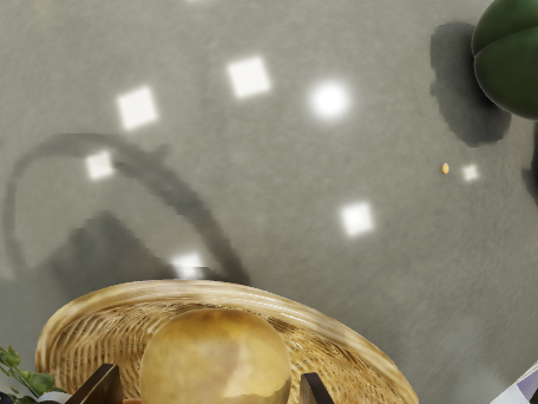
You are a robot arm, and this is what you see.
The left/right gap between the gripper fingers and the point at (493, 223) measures 19 centimeters right.
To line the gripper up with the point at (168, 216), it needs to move 2 centimeters left.
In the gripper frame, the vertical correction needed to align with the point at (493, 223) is 6 centimeters up.
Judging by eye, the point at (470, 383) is 15 centimeters from the camera.
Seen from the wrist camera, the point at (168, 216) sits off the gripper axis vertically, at 8 centimeters up.
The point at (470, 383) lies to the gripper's right.
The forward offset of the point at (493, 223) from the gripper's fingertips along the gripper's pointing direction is 2 centimeters.
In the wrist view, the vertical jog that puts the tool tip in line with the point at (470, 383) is 9 centimeters down.
